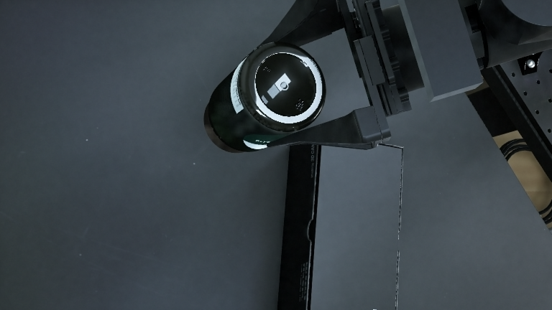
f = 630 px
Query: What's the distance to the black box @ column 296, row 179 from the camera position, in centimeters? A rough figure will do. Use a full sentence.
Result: The z-distance from the camera to the black box @ column 296, row 179 is 67 cm.
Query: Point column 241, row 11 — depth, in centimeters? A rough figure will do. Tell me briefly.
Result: Point column 241, row 11 sits 71 cm from the camera.
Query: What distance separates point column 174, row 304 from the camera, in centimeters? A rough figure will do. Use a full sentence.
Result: Relative to the camera, point column 174, row 304 sits at a depth of 63 cm.
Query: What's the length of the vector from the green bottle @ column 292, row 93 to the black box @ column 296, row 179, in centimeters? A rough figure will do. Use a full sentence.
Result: Measured in 3D, the distance from the green bottle @ column 292, row 93 to the black box @ column 296, row 179 is 25 cm.
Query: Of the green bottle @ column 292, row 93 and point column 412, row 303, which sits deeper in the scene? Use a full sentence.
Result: Between the green bottle @ column 292, row 93 and point column 412, row 303, the object deeper in the scene is point column 412, row 303.
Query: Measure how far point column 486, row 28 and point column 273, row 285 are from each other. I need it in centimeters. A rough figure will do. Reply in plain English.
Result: Straight-line distance, point column 486, row 28 to point column 273, row 285: 39 cm.
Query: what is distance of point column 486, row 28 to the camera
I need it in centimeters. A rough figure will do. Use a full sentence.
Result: The estimated depth of point column 486, row 28 from the camera is 37 cm.
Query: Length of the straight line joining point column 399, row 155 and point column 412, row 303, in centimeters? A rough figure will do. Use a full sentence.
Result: The 3D distance between point column 399, row 155 and point column 412, row 303 comes to 18 cm.
